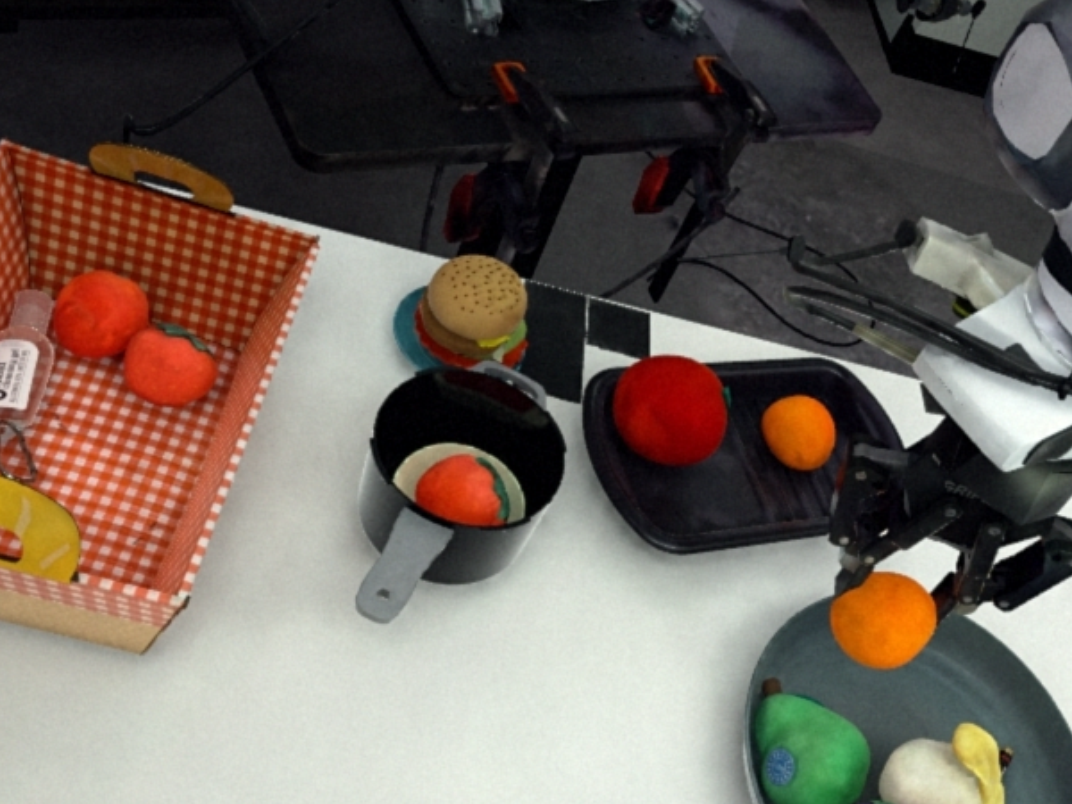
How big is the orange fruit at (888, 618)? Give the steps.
Real size ≈ 5.6 cm
Edge pixels: (844, 650), (927, 590)
Size in pixels = sqrt((927 - 844)^2 + (650 - 590)^2) = 102 px
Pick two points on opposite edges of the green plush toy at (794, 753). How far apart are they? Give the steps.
Real size ≈ 7.5 cm
Edge pixels: (754, 731), (862, 790)
Size in pixels = sqrt((862 - 754)^2 + (790 - 731)^2) = 123 px
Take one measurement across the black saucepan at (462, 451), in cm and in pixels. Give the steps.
Real size ≈ 13.2 cm
Edge pixels: (458, 585), (465, 369)
Size in pixels = sqrt((465 - 458)^2 + (585 - 369)^2) = 216 px
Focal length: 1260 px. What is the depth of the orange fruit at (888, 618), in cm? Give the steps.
Distance from the camera = focal length * real size / size in pixels = 1260 * 5.6 / 102 = 69.2 cm
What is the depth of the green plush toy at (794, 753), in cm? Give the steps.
Distance from the camera = focal length * real size / size in pixels = 1260 * 7.5 / 123 = 76.8 cm
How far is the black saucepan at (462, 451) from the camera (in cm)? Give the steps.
Distance from the camera = focal length * real size / size in pixels = 1260 * 13.2 / 216 = 77.0 cm
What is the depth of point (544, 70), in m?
1.08
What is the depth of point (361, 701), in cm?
71.4
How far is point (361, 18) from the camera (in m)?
1.04
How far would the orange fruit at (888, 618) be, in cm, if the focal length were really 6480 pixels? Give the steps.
Distance from the camera = focal length * real size / size in pixels = 6480 * 5.6 / 102 = 355.8 cm
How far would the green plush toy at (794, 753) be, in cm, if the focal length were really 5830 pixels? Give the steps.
Distance from the camera = focal length * real size / size in pixels = 5830 * 7.5 / 123 = 355.5 cm
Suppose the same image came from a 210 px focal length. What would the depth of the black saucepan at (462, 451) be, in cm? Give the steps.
Distance from the camera = focal length * real size / size in pixels = 210 * 13.2 / 216 = 12.8 cm
